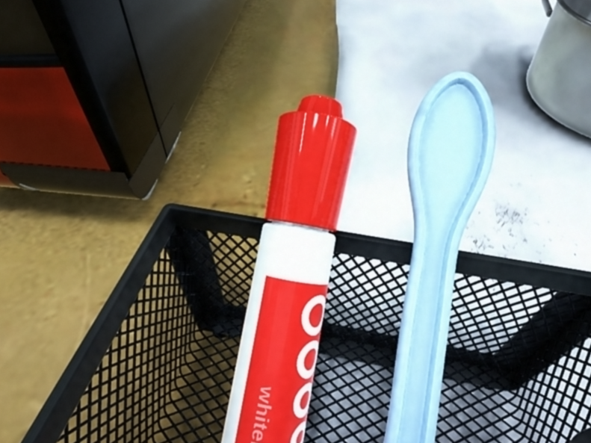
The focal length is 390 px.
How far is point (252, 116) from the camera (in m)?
0.242
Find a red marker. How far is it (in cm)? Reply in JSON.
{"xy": [280, 420], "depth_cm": 7.7}
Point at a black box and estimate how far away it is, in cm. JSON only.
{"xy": [558, 328], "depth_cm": 10.7}
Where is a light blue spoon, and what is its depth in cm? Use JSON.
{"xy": [437, 137], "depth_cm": 9.4}
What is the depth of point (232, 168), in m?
0.209
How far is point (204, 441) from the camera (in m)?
0.122
